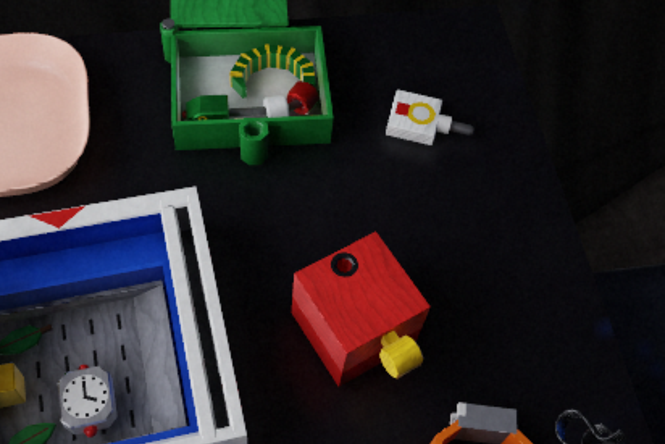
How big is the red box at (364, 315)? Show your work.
True size ≈ 8.0 cm
Opposite edges: (327, 256), (402, 375)
Apparent size = √((402 - 327)² + (375 - 256)²) = 141 px
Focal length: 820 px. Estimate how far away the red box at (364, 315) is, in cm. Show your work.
Distance = focal length × true size / apparent size = 820 × 8.0 / 141 = 46.5 cm
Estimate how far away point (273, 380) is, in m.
0.492
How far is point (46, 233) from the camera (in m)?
0.482
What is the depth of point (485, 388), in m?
0.496
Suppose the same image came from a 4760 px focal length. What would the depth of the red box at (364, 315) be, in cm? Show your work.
Distance = focal length × true size / apparent size = 4760 × 8.0 / 141 = 270.1 cm
